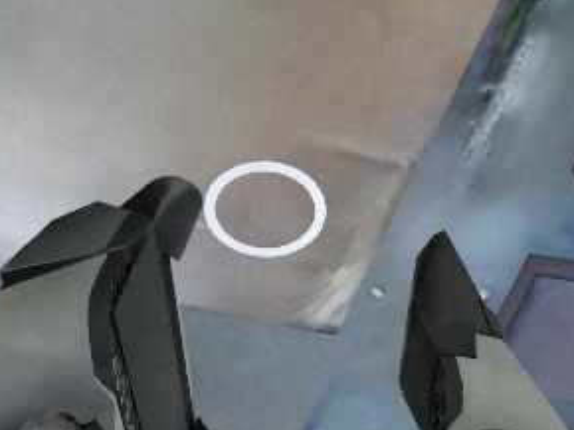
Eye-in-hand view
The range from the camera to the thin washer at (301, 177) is 0.14 metres.
